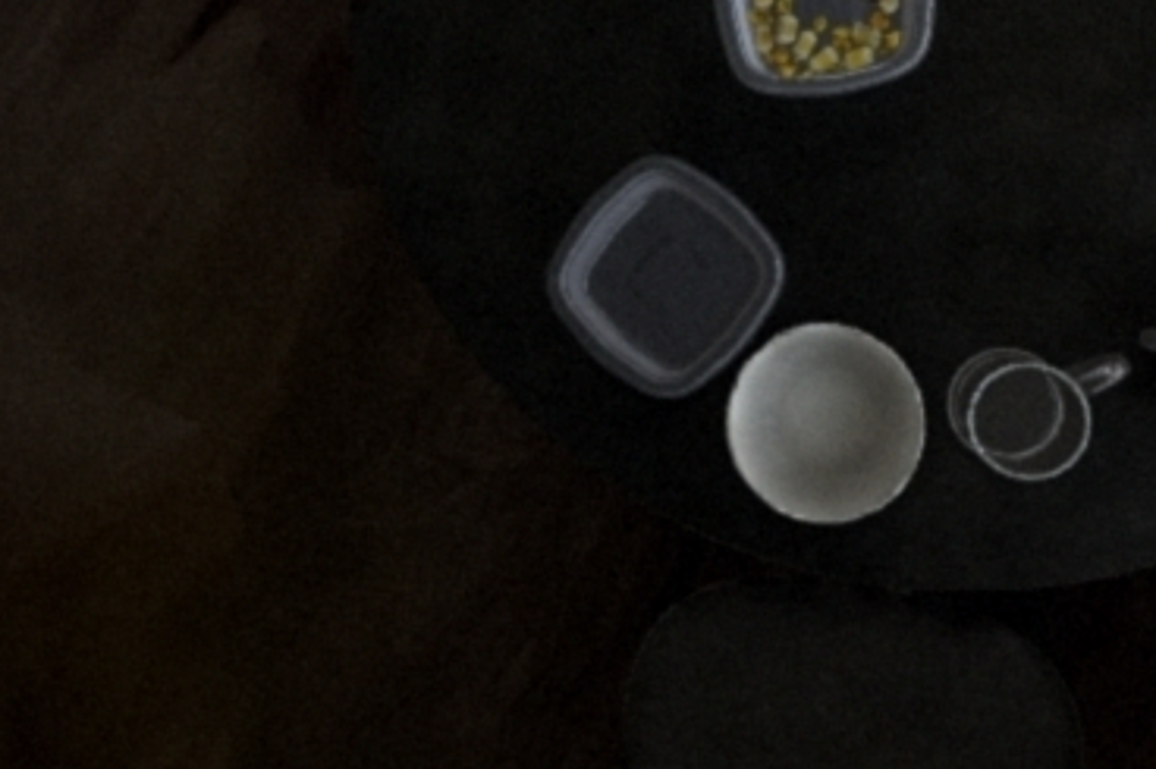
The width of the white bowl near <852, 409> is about 0.5 feet.
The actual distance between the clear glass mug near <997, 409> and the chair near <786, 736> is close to 1.7 feet.
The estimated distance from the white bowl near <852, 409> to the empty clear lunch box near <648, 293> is 0.7 feet.
